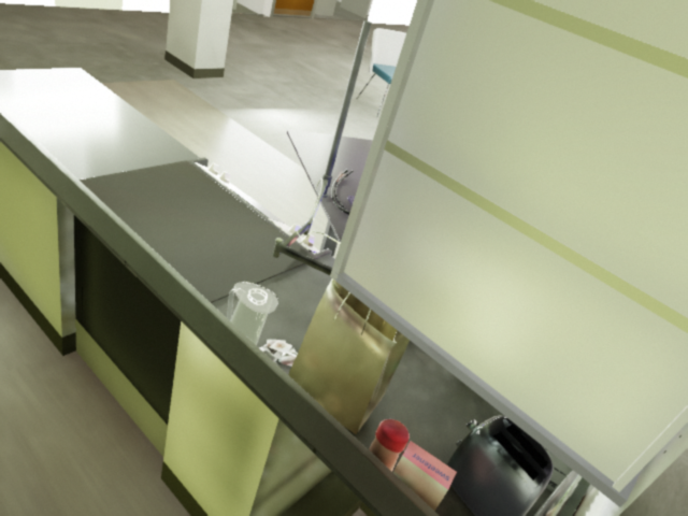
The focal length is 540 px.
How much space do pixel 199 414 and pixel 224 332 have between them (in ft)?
1.330

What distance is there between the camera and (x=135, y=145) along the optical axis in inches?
91.02

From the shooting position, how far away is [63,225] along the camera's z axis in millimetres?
2020

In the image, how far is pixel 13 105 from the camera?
2.311 m

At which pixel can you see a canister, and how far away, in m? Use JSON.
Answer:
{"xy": [388, 435], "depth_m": 1.194}

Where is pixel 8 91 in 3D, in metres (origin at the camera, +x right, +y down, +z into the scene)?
(-1.502, -0.743, 2.401)

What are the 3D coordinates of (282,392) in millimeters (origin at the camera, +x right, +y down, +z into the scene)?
(-156, 340, 1354)

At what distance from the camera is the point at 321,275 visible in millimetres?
1905

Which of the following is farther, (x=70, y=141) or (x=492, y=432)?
(x=70, y=141)

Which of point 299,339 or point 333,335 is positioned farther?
point 299,339

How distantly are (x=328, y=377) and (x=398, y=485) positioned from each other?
32.9 cm

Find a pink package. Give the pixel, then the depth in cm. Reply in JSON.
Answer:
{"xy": [431, 477], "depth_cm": 114.4}

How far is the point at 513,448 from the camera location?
1.230m

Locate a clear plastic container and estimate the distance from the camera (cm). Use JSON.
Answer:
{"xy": [253, 309], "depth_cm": 140.4}

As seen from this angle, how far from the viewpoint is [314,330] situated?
141.0cm

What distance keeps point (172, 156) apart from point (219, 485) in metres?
1.353

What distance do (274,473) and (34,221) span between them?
1.392 meters

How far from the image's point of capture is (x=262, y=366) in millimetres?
1375

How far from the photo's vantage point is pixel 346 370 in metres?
1.357

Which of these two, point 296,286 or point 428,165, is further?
point 296,286
